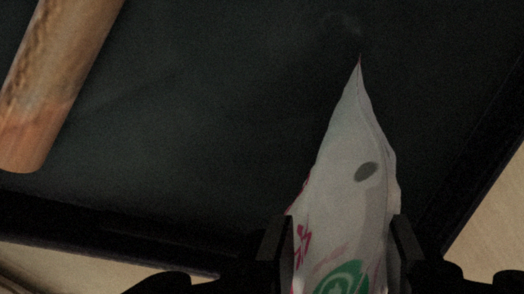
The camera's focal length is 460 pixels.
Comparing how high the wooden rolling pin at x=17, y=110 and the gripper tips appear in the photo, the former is higher.
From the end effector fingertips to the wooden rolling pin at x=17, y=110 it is 0.155m.
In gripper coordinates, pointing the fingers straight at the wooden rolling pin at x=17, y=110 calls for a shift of 0.139m to the left and 0.037m up.
